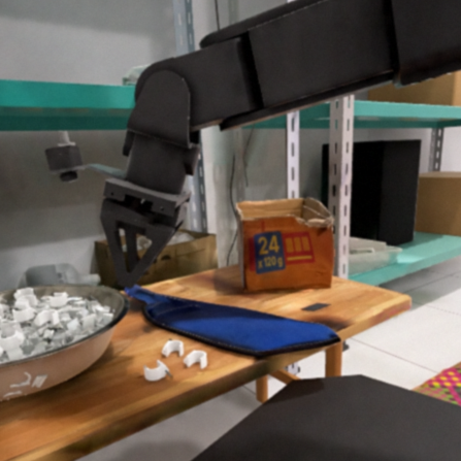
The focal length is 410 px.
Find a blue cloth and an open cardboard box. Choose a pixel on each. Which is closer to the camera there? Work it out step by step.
Blue cloth: at (271, 339), depth ≈ 47.9 cm
Open cardboard box: at (293, 226), depth ≈ 64.2 cm
Compare the depths: 47.9 < 64.2
Answer: blue cloth
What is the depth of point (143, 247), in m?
1.097
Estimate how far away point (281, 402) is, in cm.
46.7
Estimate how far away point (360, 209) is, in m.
1.402
